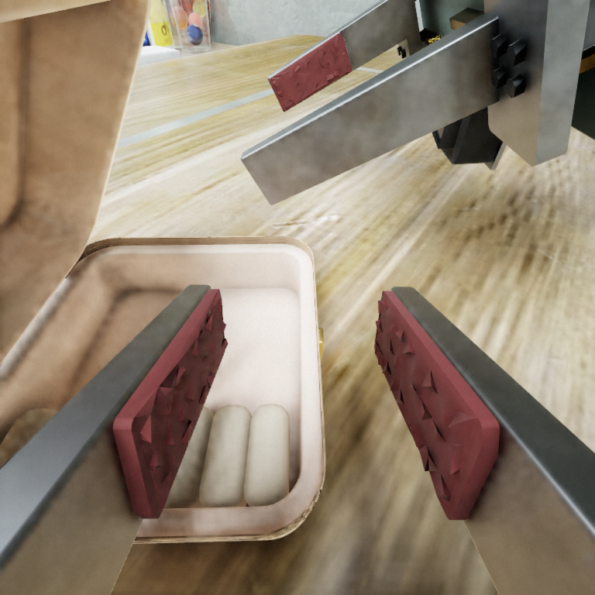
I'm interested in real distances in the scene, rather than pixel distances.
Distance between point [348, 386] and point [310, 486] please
I'd say 4.6 centimetres.
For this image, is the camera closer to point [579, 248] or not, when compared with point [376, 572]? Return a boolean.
false
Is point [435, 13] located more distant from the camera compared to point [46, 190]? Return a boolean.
true
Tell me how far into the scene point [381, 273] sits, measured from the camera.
The depth is 14.8 centimetres.
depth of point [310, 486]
It's about 6.7 centimetres away.
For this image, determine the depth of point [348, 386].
It's 10.8 centimetres away.
